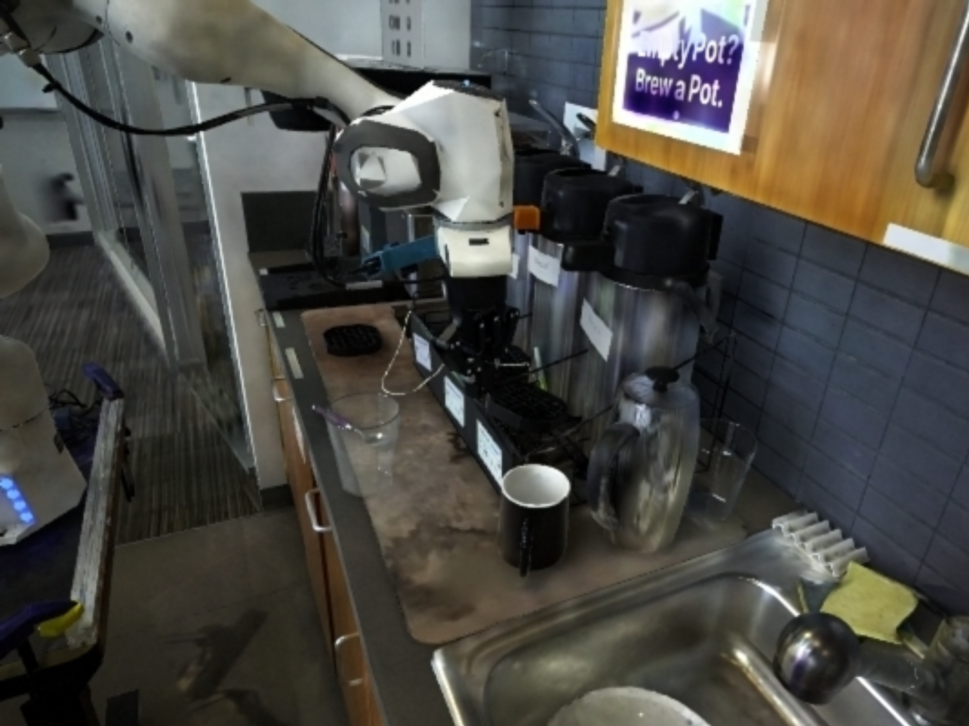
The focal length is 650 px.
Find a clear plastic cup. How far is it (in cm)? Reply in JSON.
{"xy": [369, 450], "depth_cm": 82.4}
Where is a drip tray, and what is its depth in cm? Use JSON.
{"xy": [511, 419], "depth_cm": 84.6}
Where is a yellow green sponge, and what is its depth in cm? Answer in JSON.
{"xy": [875, 606], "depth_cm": 74.3}
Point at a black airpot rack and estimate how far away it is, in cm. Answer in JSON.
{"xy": [442, 386], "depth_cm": 106.2}
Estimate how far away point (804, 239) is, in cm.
86.8
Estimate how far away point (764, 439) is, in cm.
99.3
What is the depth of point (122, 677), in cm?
152.8
